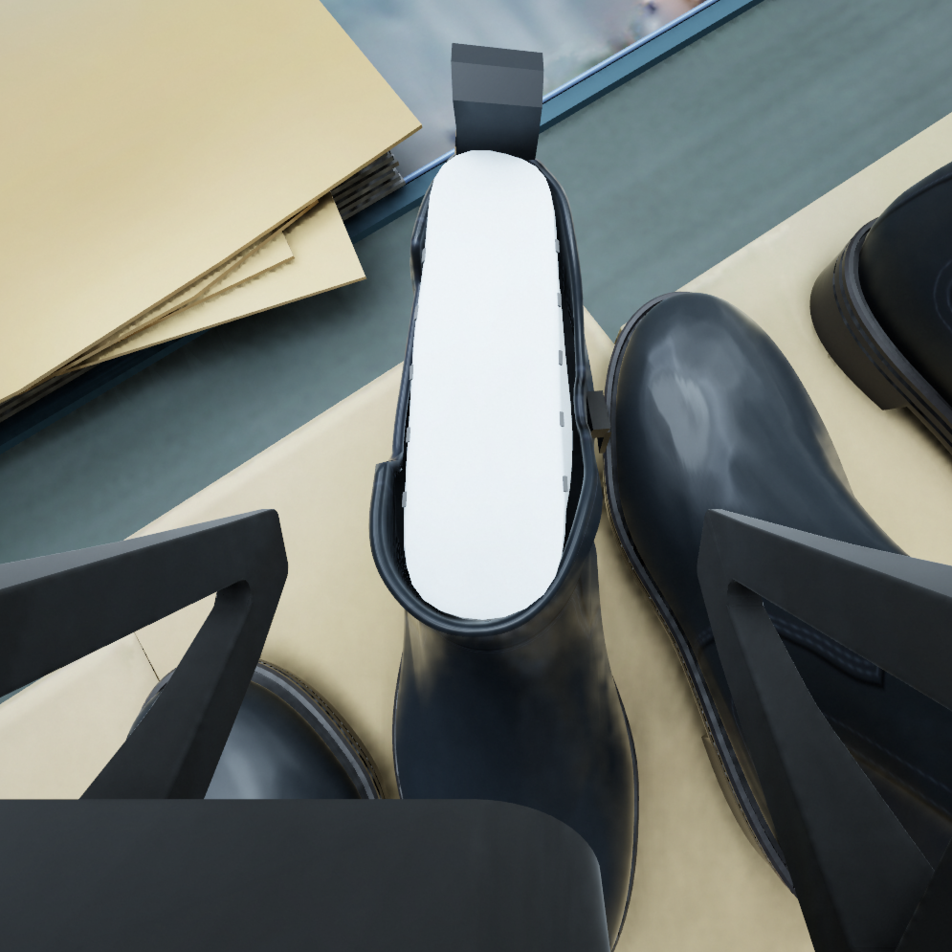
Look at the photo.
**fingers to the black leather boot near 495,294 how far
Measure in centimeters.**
4.9 cm

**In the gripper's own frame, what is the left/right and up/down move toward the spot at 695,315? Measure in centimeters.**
Right by 7.8 cm / up by 1.8 cm

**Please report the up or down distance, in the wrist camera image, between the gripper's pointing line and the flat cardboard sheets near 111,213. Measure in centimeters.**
Up by 5.5 cm

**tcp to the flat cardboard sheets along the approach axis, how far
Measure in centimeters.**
28.0 cm

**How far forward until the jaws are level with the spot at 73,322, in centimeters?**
23.8 cm

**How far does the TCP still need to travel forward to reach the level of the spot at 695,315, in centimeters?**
14.1 cm

